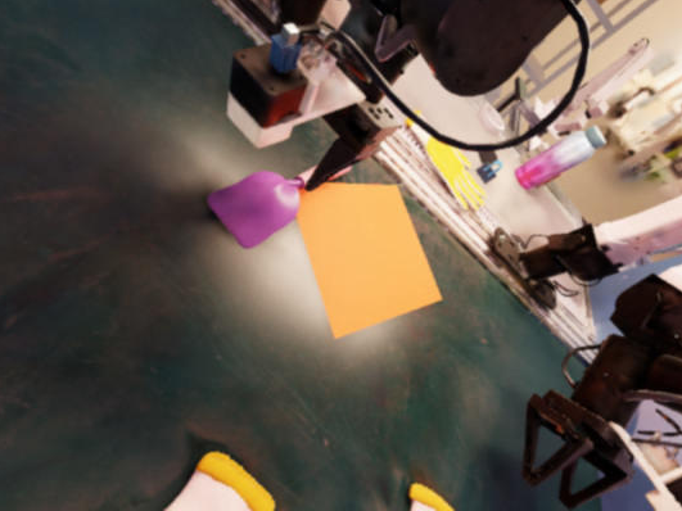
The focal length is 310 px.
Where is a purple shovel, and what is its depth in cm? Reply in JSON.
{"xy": [243, 211], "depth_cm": 31.9}
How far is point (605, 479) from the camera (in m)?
0.371
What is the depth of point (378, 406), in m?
0.341
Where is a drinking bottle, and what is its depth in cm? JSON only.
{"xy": [550, 162], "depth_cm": 77.4}
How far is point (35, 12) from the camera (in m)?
0.288
